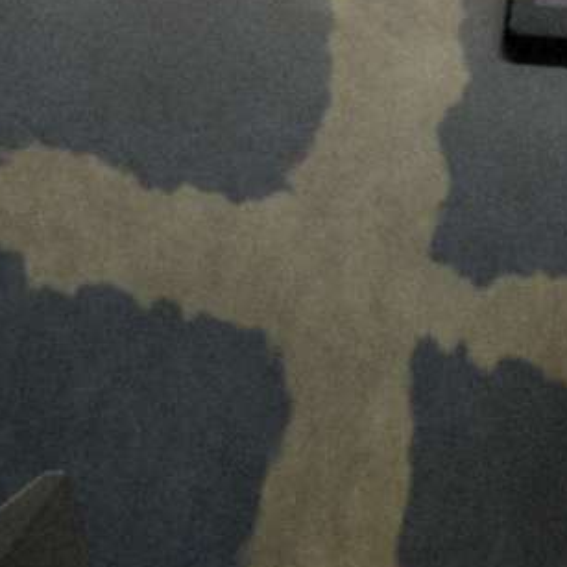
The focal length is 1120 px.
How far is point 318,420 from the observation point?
51.1 centimetres

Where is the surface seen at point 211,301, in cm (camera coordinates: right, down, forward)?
(-3.3, 0.8, 51.8)

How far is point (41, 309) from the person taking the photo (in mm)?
517

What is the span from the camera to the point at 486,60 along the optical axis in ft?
1.767

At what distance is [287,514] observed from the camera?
504 millimetres

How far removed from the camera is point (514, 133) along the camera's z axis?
53.3 centimetres

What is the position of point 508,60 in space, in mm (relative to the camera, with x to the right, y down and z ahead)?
(111, -110, 539)

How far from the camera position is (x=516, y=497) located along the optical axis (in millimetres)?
507

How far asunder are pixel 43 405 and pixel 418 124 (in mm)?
215

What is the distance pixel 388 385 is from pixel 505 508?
0.249 ft

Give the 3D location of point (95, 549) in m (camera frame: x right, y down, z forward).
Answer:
(-0.080, 0.113, 0.501)

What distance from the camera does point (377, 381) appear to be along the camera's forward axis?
51.4 cm

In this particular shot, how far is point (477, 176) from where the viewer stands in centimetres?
52.9

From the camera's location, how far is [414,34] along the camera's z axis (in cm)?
54.0

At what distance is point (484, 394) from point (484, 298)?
44 mm

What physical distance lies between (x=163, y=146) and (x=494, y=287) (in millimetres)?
169
